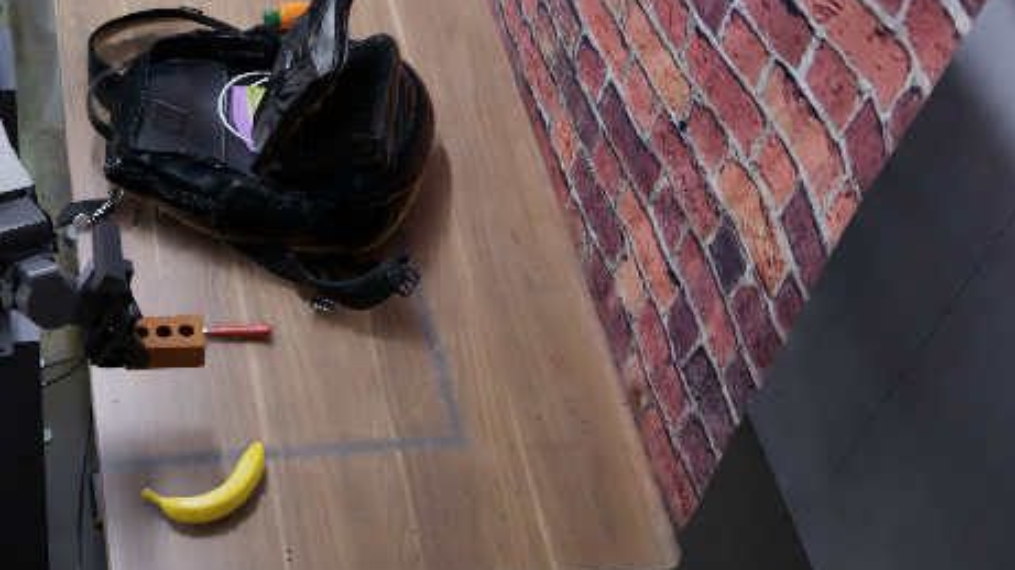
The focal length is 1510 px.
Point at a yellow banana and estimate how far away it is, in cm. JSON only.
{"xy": [203, 507], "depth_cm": 187.1}
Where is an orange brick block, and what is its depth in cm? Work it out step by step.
Pixel: (175, 331)
Endpoints: (166, 314), (166, 369)
Size in pixels = 369 - 314 = 55 px
True size: about 6.9 cm
Depth = focal length * true size / size in pixels = 1510 * 6.9 / 55 = 189.4 cm
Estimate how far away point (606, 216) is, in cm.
219.0
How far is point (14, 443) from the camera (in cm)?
220.7
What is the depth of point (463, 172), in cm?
233.3
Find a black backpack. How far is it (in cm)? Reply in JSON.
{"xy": [331, 102], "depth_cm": 215.9}
